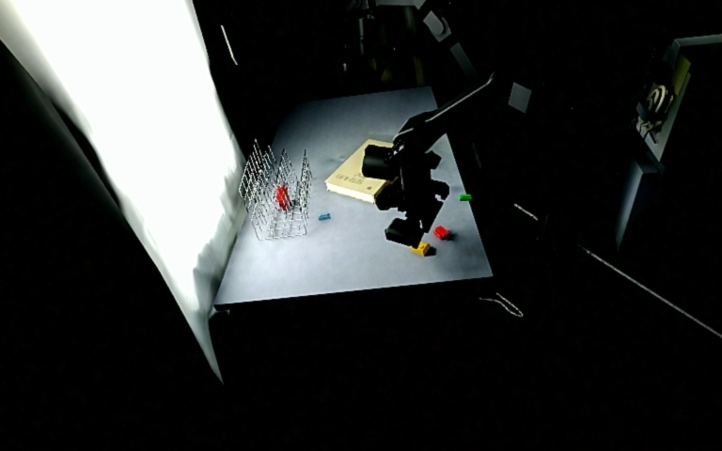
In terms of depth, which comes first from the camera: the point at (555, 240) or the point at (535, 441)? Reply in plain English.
The point at (555, 240) is closest.
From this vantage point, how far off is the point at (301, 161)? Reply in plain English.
133.1 cm or so.
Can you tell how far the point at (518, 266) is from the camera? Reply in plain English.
About 88.8 cm.
